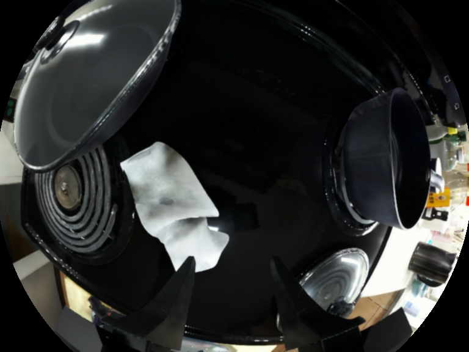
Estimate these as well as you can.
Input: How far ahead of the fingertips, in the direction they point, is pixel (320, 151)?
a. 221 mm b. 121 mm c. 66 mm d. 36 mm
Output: b.
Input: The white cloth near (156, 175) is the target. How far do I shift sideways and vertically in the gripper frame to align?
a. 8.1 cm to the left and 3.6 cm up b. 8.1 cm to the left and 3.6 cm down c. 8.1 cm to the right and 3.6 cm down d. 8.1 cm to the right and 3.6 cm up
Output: a.
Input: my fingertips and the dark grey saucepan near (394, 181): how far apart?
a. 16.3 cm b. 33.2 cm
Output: b.
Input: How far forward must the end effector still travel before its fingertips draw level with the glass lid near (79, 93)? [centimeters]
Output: 2.1 cm
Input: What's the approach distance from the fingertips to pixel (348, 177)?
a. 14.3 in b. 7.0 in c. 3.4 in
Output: c.
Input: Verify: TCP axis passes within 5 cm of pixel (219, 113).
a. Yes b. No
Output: b.
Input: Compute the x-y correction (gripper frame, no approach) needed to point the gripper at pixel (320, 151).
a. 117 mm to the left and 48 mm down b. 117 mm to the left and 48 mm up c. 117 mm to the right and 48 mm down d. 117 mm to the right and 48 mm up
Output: d.
